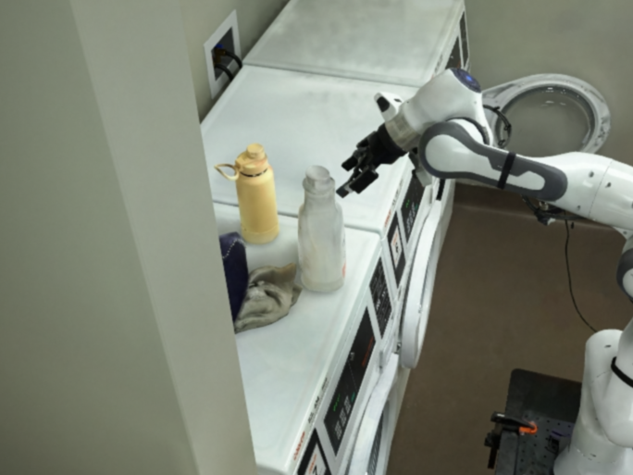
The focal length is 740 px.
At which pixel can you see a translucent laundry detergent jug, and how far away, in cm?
(320,218), 157.7 cm

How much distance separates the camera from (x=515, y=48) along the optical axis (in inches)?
119.70

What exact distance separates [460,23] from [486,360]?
51.49 inches

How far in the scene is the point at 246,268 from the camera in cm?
169.8

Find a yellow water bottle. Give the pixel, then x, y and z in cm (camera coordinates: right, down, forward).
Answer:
(264, 215), at (-12.4, -5.3, 177.0)

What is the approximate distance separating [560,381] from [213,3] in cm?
162.5

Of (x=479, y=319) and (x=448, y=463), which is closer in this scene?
(x=448, y=463)

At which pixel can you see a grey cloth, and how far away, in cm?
(266, 308), 164.8 cm

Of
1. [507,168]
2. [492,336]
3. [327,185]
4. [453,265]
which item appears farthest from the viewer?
[453,265]

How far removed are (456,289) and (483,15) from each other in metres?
1.151

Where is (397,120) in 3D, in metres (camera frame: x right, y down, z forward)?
(0.154, -0.221, 1.407)

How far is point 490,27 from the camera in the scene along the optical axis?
9.873 ft

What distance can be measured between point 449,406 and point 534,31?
1516 millimetres

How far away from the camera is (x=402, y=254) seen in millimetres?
2055

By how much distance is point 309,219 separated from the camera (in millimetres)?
1578

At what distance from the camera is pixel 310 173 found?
61.26 inches

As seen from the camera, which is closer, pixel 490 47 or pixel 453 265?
pixel 490 47

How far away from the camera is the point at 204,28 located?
8.092ft

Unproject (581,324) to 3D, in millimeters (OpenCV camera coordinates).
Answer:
(1097, 360, 3068)

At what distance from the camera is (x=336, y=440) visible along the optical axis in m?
1.617
